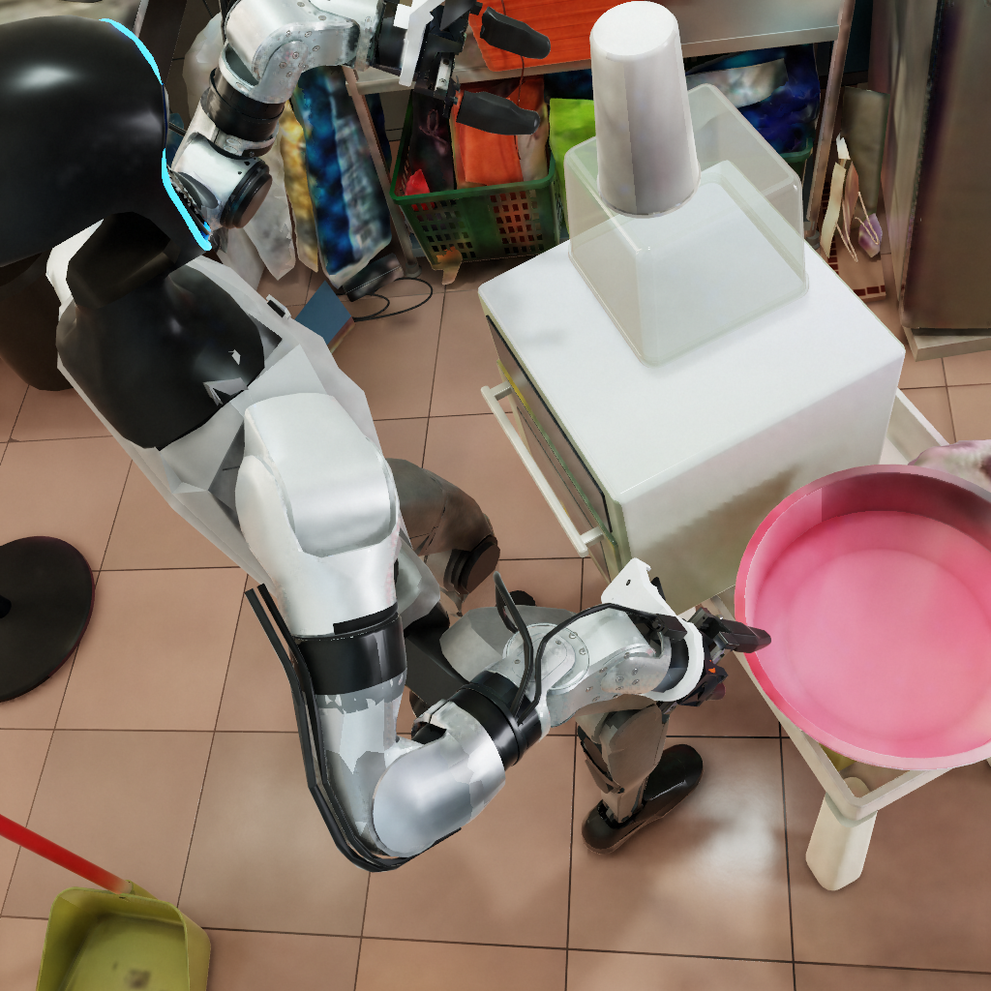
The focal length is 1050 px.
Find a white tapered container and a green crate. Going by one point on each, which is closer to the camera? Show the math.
White tapered container: at (645, 161), depth ≈ 83.3 cm
Green crate: at (444, 223), depth ≈ 192.2 cm
Comparison: 83.3 < 192.2
Answer: white tapered container
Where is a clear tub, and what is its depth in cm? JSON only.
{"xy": [733, 278], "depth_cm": 92.5}
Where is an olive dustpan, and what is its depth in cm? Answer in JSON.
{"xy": [116, 934], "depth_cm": 158.6}
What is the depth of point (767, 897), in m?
1.419
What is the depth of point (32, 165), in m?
0.472
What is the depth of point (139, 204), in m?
0.513
